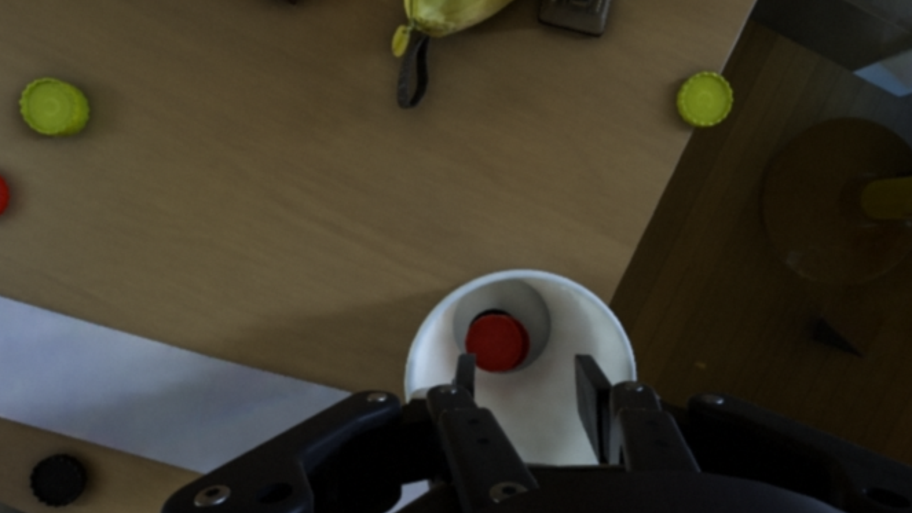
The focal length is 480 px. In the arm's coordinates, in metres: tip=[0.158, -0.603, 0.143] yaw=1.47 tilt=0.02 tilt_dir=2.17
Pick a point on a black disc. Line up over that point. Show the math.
Black disc: at (50, 487)
Going straight down, the gripper lands at: (507, 326)
Gap right in the image ≈ -0.282 m
Gap up in the image ≈ -0.106 m
Image right, in the arm's axes = (cos(yaw), sin(yaw)) = (cos(1.47), sin(1.47)) = (0.101, 0.995)
Image up, in the arm's axes = (-sin(yaw), cos(yaw)) = (-0.995, 0.101)
Move = gap right × image right + gap up × image up = -0.282 × (0.101, 0.995) + (-0.106) × (-0.995, 0.101) = (0.077, -0.291) m
New position = tip + move = (0.158, -0.603) + (0.077, -0.291) = (0.235, -0.894) m
Distance to move = √(0.077² + (-0.291)²) = 0.301 m
Lined up to begin with (within 0.02 m)? 0.301 ≥ 0.02, so no
